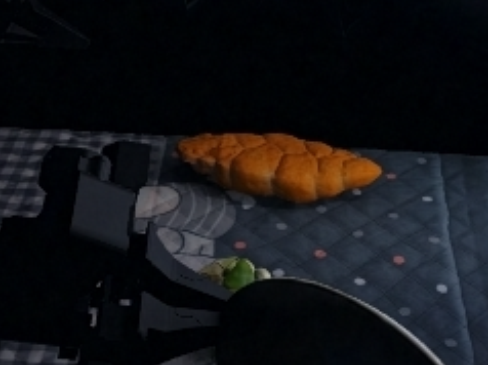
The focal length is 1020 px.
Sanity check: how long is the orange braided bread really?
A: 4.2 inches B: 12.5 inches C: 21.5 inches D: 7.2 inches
D
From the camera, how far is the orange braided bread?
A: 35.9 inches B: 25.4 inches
A
